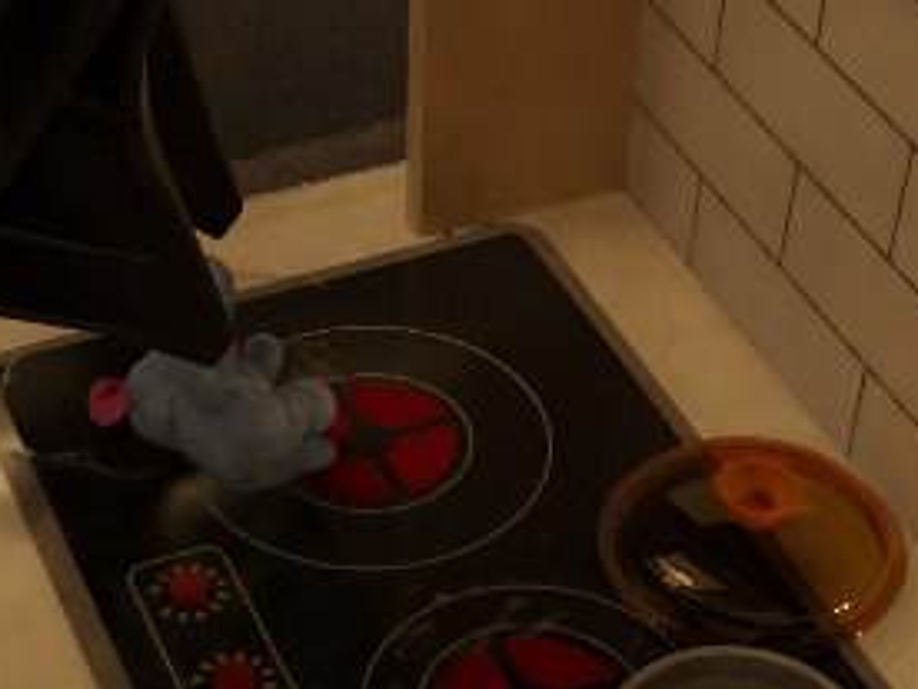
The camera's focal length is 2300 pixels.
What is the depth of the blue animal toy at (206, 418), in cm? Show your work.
Physical size: about 6.0 cm
Edges: (136, 430), (335, 398)
Apparent size = sqrt((335 - 136)^2 + (430 - 398)^2) = 202 px
Distance = focal length * physical size / apparent size = 2300 * 6.0 / 202 = 68.3 cm
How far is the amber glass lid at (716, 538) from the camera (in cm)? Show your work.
Physical size: about 8.6 cm
Edges: (596, 525), (907, 561)
Apparent size = sqrt((907 - 596)^2 + (561 - 525)^2) = 313 px
Distance = focal length * physical size / apparent size = 2300 * 8.6 / 313 = 63.2 cm
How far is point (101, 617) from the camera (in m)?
0.636
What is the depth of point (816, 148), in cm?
64.5
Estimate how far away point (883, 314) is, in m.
0.635
